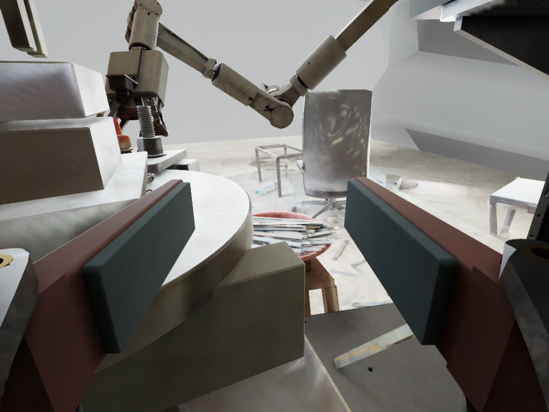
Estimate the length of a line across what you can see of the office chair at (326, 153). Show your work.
Real size ≈ 42.6 cm
Opposite edges: (302, 151), (369, 157)
Size in pixels = √((369 − 302)² + (157 − 151)²) = 67 px
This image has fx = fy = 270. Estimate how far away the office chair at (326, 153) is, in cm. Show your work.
Depth = focal length × real size ÷ size in pixels = 270 × 42.6 ÷ 67 = 171.7 cm
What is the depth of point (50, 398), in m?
0.040
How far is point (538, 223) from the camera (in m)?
0.485
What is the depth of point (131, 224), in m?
0.064
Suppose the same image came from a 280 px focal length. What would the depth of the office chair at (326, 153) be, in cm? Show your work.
Depth = focal length × real size ÷ size in pixels = 280 × 42.6 ÷ 67 = 178.0 cm
